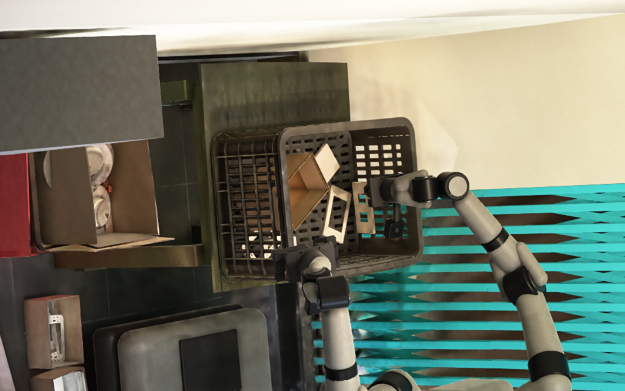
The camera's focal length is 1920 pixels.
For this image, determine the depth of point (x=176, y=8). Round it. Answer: 279 centimetres
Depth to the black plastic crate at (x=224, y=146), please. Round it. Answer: 417 centimetres
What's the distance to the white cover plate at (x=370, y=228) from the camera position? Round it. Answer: 443 centimetres
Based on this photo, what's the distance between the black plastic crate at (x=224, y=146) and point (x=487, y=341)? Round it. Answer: 96 centimetres
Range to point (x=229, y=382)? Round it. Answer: 467 centimetres
